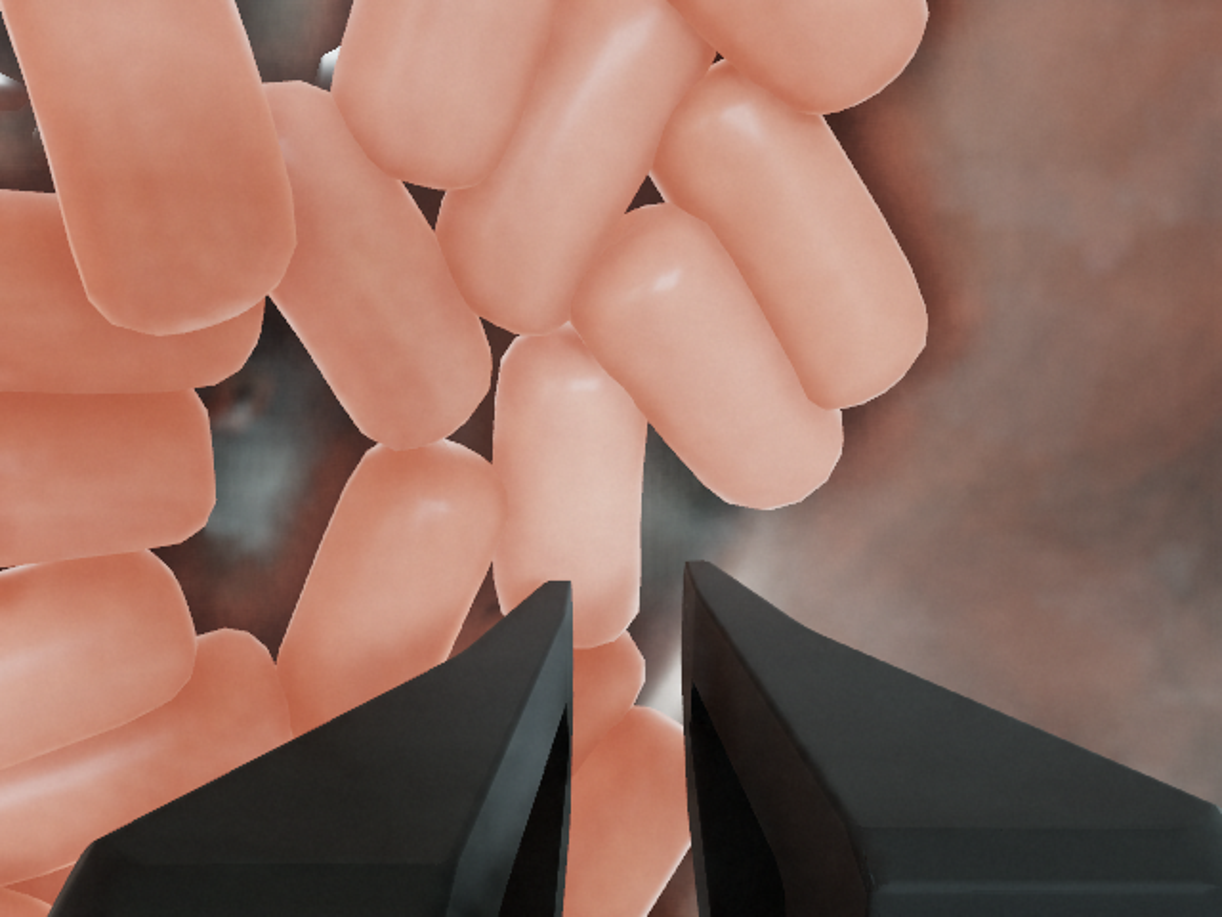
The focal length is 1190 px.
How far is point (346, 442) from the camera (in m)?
0.14
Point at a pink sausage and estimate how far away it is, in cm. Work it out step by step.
Position in the image: (848, 270)
Opposite edges: (692, 88), (902, 378)
Size in pixels = √((902 - 692)² + (378 - 88)²) = 358 px
Physical size ≈ 3.9 cm
Distance from the camera = focal length · physical size / size in pixels = 1190 · 3.9 / 358 = 13.0 cm
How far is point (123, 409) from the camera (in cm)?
11.4
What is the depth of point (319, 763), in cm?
7.0
